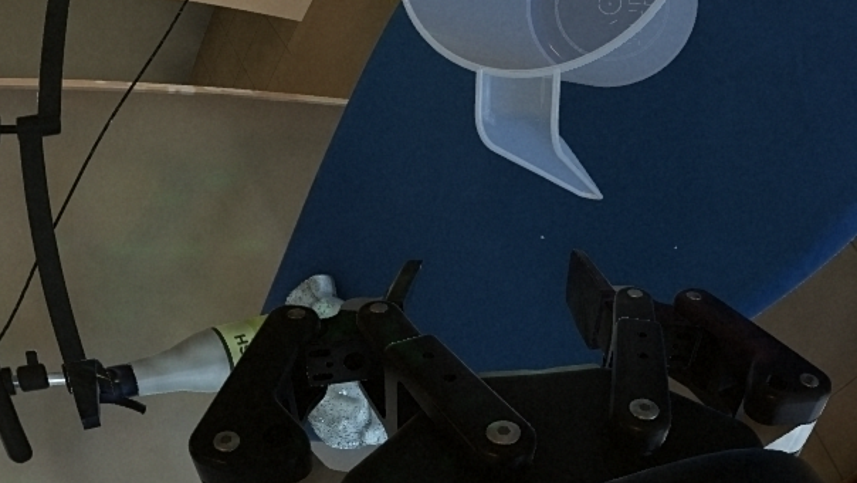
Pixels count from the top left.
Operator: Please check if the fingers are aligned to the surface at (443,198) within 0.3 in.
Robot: no
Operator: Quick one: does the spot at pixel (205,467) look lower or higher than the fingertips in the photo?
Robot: lower
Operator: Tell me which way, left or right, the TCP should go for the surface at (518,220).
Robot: right
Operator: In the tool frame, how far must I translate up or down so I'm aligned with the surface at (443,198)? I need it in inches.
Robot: down by 0.7 in
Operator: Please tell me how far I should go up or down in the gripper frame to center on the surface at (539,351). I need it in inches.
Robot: down by 4.1 in
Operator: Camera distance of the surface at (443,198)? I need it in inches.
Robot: about 13.1 in
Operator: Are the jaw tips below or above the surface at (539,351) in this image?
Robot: above
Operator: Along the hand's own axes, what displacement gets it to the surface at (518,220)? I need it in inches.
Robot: right by 1.7 in, then down by 0.8 in, then forward by 4.8 in
